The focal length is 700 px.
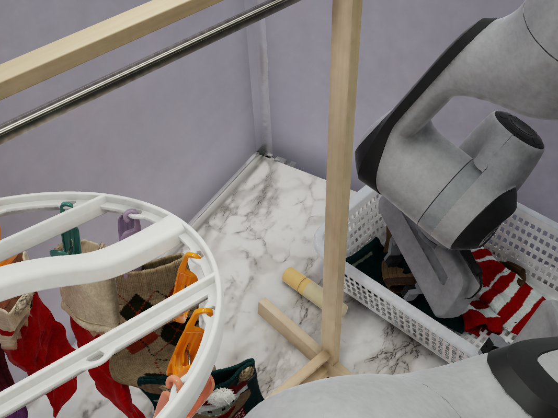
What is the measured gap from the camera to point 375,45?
101.5 cm

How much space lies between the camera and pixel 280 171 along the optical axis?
1226mm

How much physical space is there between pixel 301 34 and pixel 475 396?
77.8cm

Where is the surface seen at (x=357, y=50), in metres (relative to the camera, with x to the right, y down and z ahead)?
(0.067, -0.135, 0.595)

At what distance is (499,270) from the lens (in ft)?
3.274

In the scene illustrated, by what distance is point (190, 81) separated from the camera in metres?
1.007

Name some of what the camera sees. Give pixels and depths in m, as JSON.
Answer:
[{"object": "wooden stand", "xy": [351, 19], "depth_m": 0.568}, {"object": "small yellow bottle", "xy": [307, 291], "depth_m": 1.008}]

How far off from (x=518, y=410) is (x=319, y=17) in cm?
75.6

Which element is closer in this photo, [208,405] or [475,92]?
[208,405]

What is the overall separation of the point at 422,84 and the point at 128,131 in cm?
41.6

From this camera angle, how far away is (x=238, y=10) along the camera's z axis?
1.054 m

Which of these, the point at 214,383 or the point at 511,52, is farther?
the point at 511,52

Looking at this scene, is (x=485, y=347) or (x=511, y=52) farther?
(x=485, y=347)

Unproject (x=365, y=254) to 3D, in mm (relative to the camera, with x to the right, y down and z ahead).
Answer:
(129, 68, 1044)

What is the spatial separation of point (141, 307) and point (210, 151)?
1.787ft

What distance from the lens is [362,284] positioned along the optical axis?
0.909 m

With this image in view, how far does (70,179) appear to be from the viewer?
0.853 meters

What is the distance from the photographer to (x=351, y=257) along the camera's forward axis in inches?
40.39
